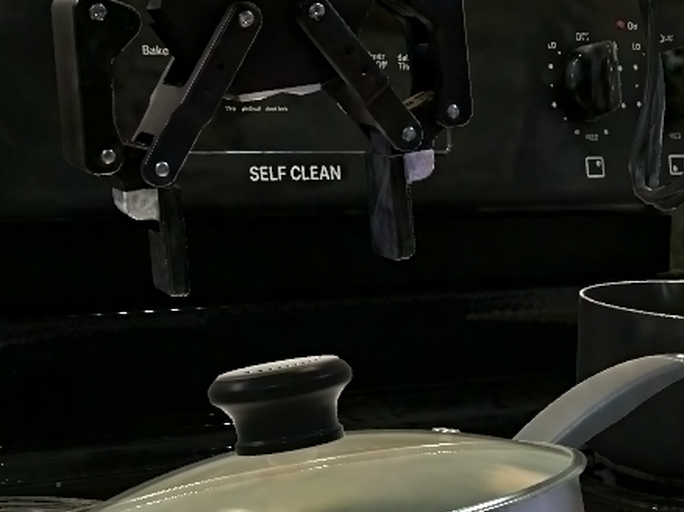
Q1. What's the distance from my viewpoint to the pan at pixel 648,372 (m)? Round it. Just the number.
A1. 0.83

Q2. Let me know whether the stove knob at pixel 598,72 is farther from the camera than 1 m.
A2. yes

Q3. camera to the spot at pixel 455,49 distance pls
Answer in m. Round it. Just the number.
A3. 0.66

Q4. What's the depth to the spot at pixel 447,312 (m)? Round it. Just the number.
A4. 1.23

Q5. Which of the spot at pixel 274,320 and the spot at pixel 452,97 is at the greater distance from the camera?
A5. spot at pixel 274,320

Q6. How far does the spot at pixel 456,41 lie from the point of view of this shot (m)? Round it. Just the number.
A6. 0.66

